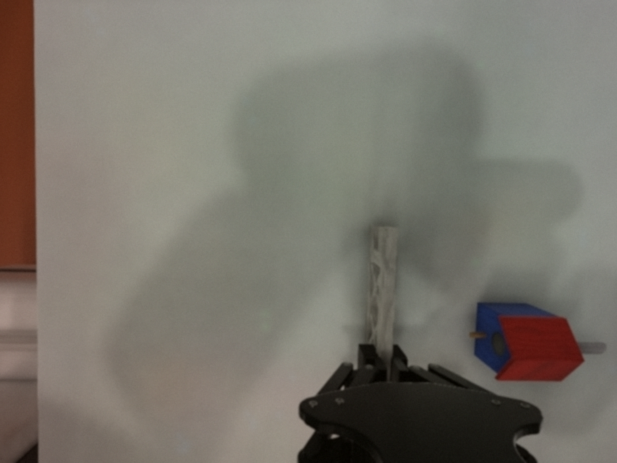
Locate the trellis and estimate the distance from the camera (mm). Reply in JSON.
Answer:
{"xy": [385, 314], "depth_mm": 173}

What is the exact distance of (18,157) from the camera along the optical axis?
0.904 metres

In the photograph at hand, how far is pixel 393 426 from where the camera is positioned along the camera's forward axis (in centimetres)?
11.4

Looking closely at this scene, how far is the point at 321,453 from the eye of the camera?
12.7cm

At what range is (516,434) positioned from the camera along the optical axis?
11.3 cm

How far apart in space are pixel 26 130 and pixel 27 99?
8.2 cm

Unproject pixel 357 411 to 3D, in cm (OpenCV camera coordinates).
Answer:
(1.7, 6.5, 12.1)

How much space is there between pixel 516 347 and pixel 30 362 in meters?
0.764

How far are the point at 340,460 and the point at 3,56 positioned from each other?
1236 millimetres

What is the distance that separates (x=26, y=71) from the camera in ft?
2.921

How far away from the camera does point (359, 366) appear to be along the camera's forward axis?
185 mm

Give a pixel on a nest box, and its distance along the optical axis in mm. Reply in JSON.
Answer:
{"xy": [508, 346], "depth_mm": 174}

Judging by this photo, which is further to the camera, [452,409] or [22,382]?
[22,382]

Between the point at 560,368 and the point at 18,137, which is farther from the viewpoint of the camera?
the point at 18,137

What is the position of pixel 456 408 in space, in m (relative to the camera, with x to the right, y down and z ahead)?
(0.055, 0.066, 0.125)

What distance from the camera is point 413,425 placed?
0.115 metres

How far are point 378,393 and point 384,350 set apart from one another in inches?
1.64

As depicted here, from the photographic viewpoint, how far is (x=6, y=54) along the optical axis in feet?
2.906

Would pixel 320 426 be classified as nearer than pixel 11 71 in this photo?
Yes
